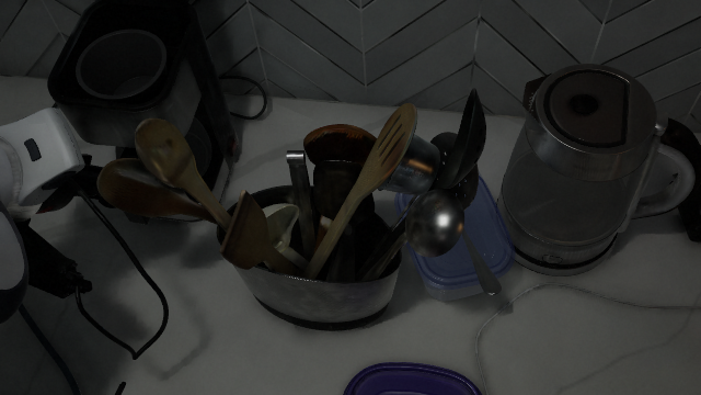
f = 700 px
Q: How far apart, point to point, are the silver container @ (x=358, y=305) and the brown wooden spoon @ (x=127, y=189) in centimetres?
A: 27.9 centimetres
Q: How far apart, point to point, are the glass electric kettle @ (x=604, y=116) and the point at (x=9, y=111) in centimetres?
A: 87.6 centimetres
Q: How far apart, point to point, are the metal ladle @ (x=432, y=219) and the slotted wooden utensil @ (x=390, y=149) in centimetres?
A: 7.8 centimetres
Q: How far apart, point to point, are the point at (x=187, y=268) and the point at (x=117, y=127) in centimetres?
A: 22.5 centimetres
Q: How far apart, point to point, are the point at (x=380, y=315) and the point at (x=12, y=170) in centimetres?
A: 44.2 centimetres
